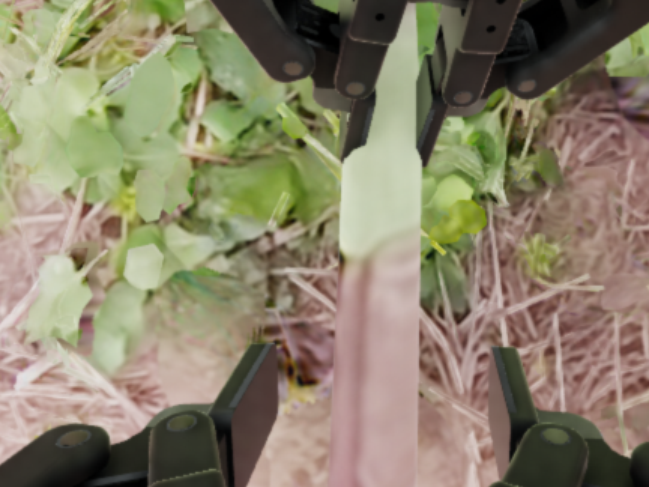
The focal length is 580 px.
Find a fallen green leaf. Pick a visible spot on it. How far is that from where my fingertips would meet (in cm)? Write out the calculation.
Where the fingertips would meet: at (383, 371), depth ≈ 16.3 cm
Fallen green leaf: at (62, 311), depth ≈ 49.1 cm
Forward = object depth - fingertip depth = 49.1 - 16.3 = 32.8 cm
Right of the fingertips ≈ -27.4 cm
Down from the fingertips ≈ 4.9 cm
Distance = sqrt(forward^2 + right^2 + down^2) = sqrt(32.8^2 + (-27.4)^2 + 4.9^2) = 43.0 cm
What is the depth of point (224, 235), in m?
0.516
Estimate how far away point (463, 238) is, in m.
0.527
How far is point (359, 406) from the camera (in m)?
0.186
